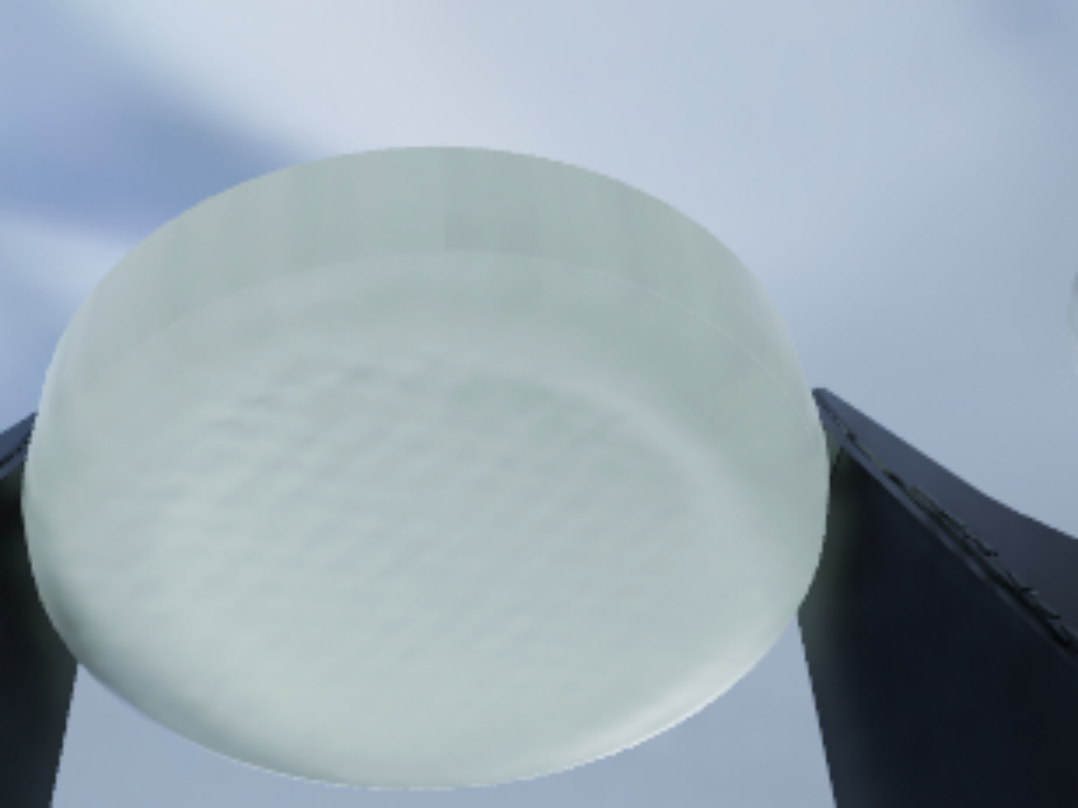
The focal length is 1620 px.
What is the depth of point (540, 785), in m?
0.25
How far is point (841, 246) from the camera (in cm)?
21.6
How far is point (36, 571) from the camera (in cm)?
12.8
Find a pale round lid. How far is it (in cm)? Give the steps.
Location: (516, 421)
Endpoints: (25, 468), (829, 468)
Apparent size = 829 - 25 = 804 px
Physical size: about 6.0 cm
Distance from the camera = focal length * physical size / apparent size = 1620 * 6.0 / 804 = 12.1 cm
